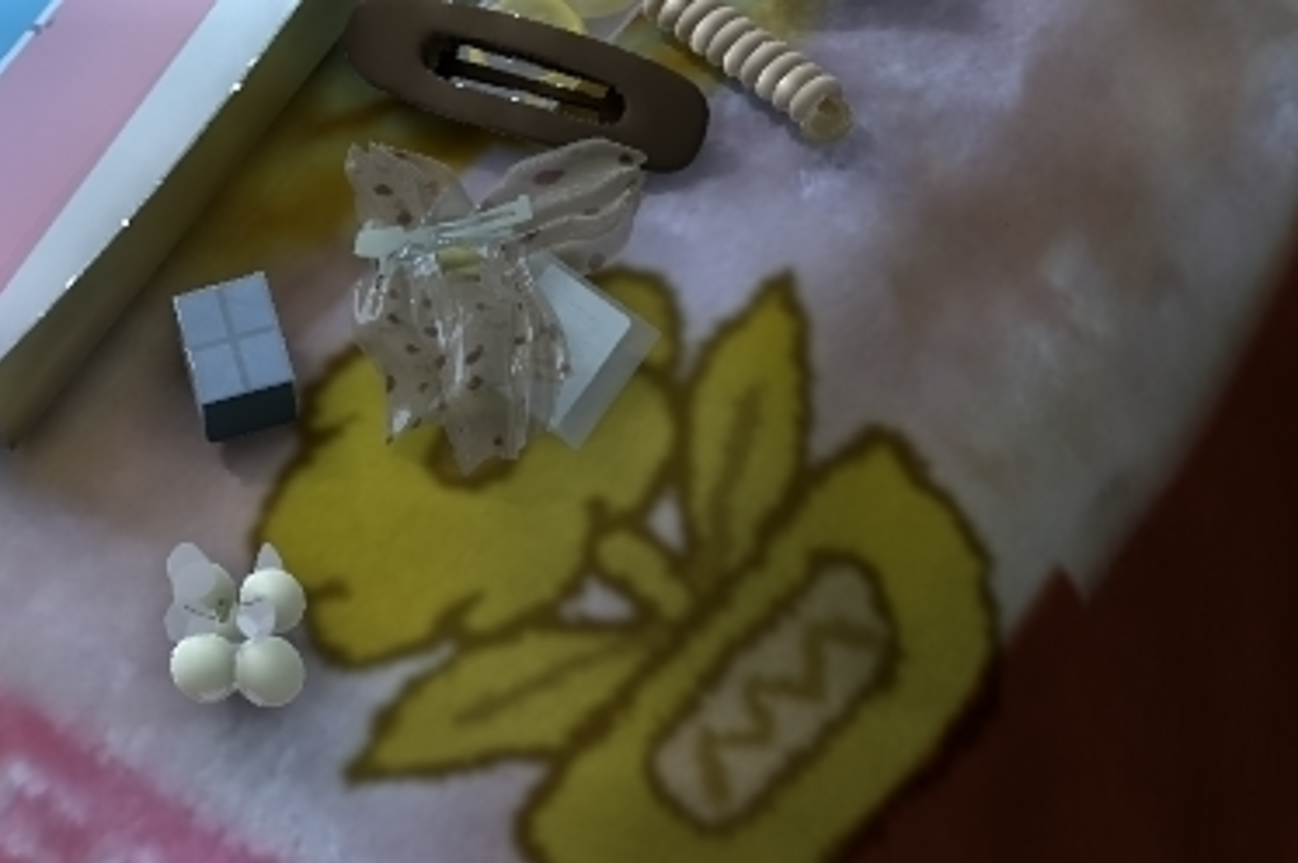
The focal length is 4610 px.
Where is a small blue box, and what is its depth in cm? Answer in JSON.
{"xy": [220, 356], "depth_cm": 134.6}
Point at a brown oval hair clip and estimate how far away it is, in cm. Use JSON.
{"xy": [408, 43], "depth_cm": 139.6}
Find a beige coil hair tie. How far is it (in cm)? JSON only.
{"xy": [704, 29], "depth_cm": 139.9}
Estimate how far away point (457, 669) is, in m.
1.323
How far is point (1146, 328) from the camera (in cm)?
141.1
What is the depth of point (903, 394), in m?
1.378
